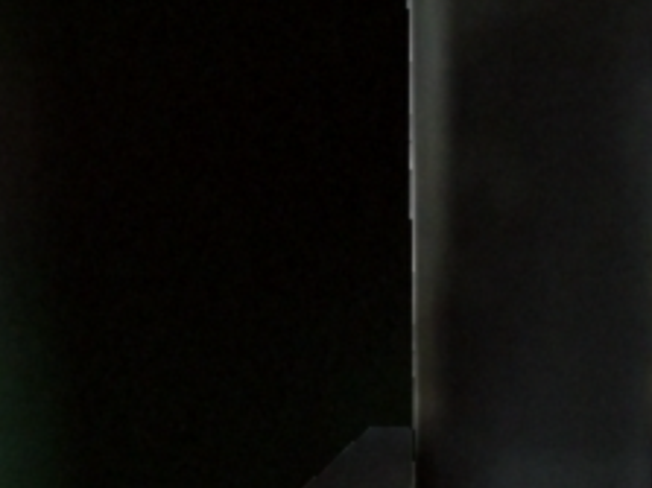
far object point x=135, y=366 vs point x=548, y=51:
Point x=135, y=366.
point x=369, y=159 depth:
9 inches.
distance from point x=548, y=51 to point x=369, y=159:
6 inches.
